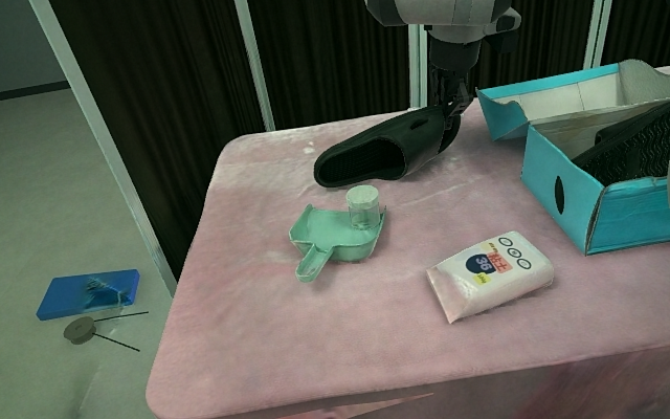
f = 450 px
Prompt: Work out how far the white pack @ x=467, y=276 is from the camera's viewpoint. Measure in centimetres. Number only.
Response: 53.5

Prompt: Please tell me the depth of the green dustpan @ x=342, y=240 as seen from the camera. Measure in centimetres. Number only.
Response: 67.5

Prompt: The spot at x=340, y=305 or the small round jar @ x=373, y=215: which one is farther away from the camera?
Response: small round jar @ x=373, y=215

Prompt: Say how far the white pack @ x=467, y=276 is from the spot at x=340, y=305. Measure in centimetres. Number only.
Response: 16.0

Prompt: Figure out whether the spot at x=348, y=90 or the black slipper @ x=354, y=163 is nearer the camera.
Response: black slipper @ x=354, y=163

